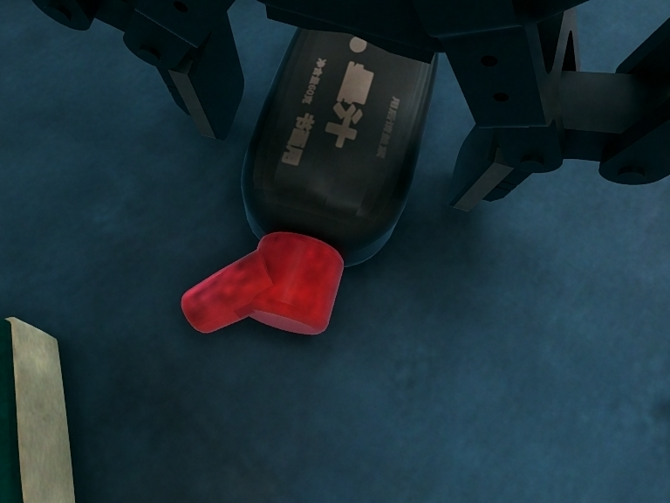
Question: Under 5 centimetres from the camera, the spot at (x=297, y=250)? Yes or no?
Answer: no

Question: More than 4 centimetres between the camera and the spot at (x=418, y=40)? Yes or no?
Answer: yes

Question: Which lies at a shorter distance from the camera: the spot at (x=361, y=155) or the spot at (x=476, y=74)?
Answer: the spot at (x=476, y=74)

